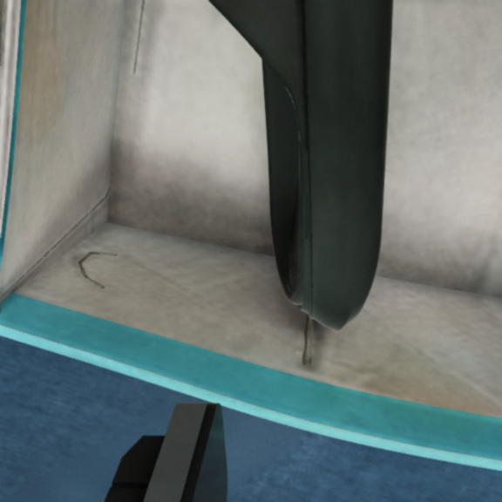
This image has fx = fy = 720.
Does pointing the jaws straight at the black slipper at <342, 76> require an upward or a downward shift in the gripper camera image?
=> up
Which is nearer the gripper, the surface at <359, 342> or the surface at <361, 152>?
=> the surface at <361, 152>
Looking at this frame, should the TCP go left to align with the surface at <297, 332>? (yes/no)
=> yes
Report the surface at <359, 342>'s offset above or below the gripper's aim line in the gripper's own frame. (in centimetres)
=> 6.1cm down
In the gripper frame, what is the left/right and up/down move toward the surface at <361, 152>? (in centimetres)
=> 0.1cm to the left, 2.5cm up
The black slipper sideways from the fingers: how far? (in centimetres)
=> 0.5cm to the left
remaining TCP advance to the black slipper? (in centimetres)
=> ~8.1cm
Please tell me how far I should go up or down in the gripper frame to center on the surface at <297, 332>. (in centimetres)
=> 5.5cm down
